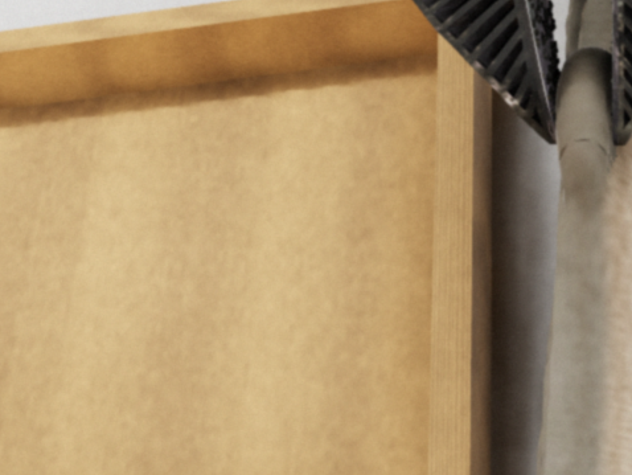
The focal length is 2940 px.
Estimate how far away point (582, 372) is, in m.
0.524
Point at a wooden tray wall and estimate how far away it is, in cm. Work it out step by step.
Position in the image: (16, 74)
Opposite edges: (47, 25), (56, 101)
Apparent span = sqrt((56 - 47)^2 + (101 - 25)^2) = 77 px
Actual span ≈ 1.9 cm
Depth = focal length * actual span / apparent span = 2940 * 1.9 / 77 = 72.5 cm
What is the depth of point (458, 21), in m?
0.535
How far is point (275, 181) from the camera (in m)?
0.656
